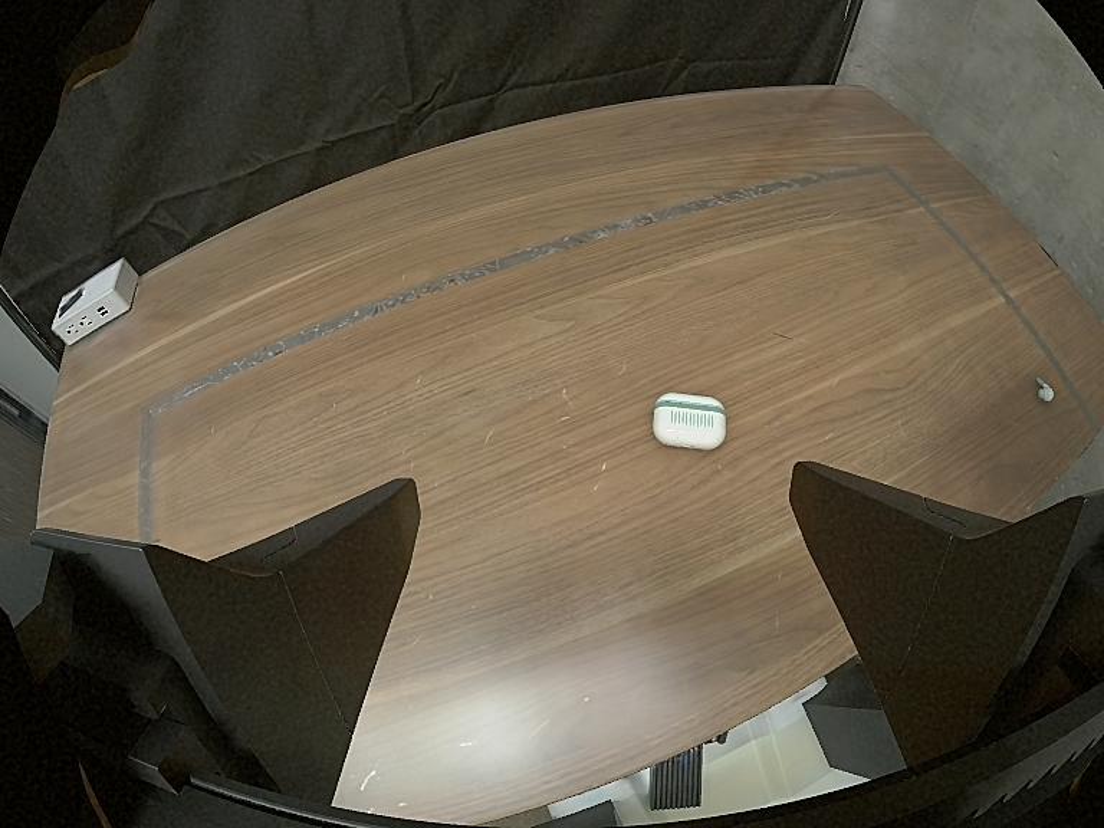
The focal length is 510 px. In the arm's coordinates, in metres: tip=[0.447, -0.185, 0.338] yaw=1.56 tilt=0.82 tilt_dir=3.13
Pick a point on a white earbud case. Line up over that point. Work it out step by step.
White earbud case: at (686, 411)
Going straight down, the gripper lands at: (587, 613)
Offset right in the image ≈ 0.083 m
Offset up in the image ≈ 0.149 m
Image right, in the arm's axes = (cos(yaw), sin(yaw)) = (cos(1.56), sin(1.56)) = (0.011, 1.000)
Image up, in the arm's axes = (-sin(yaw), cos(yaw)) = (-1.000, 0.011)
Move = offset right × image right + offset up × image up = 0.083 × (0.011, 1.000) + 0.149 × (-1.000, 0.011) = (-0.148, 0.085) m
Target = tip + move = (0.447, -0.185) + (-0.148, 0.085) = (0.299, -0.100) m
Length of the move = √((-0.148)² + 0.085²) = 0.171 m
Lined up before the move (within 0.02 m)? 0.171 ≥ 0.02, so no
